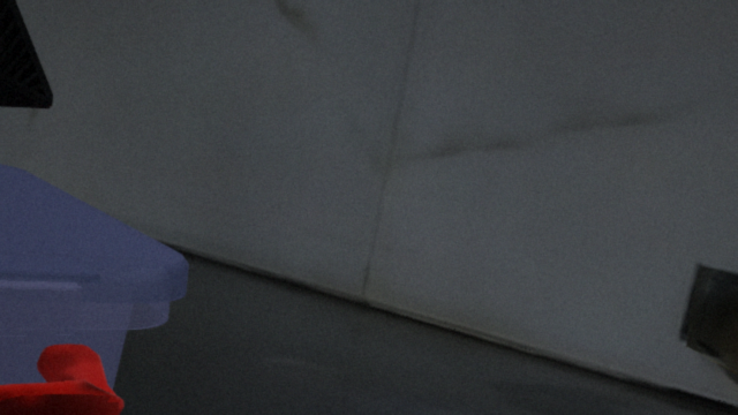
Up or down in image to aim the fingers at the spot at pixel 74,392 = Down.
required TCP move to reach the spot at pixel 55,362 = Right by 0.3 centimetres, down by 2.1 centimetres and forward by 2.4 centimetres.
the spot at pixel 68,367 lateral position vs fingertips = Right by 0.6 centimetres.
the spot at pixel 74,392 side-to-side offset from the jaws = Right by 1.5 centimetres.
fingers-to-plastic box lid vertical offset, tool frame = Up by 1.0 centimetres.
